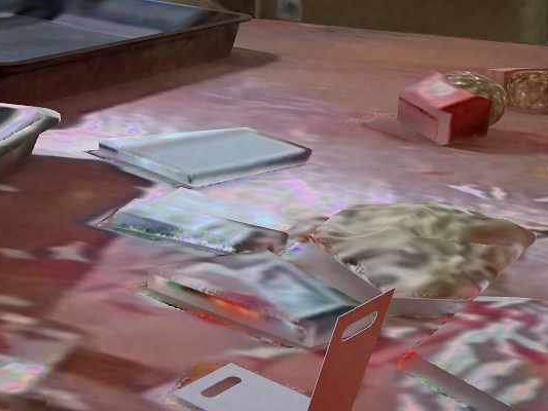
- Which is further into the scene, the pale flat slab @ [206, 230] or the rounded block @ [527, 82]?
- The rounded block.
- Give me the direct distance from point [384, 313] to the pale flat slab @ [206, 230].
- 234 millimeters.
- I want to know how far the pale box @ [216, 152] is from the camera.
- 803 millimeters.
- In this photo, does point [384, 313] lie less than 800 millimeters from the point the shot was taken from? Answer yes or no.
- Yes.
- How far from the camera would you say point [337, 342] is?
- 410 millimeters.
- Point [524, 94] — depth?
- 1027 millimeters.
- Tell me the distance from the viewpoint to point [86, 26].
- 1336 millimeters.
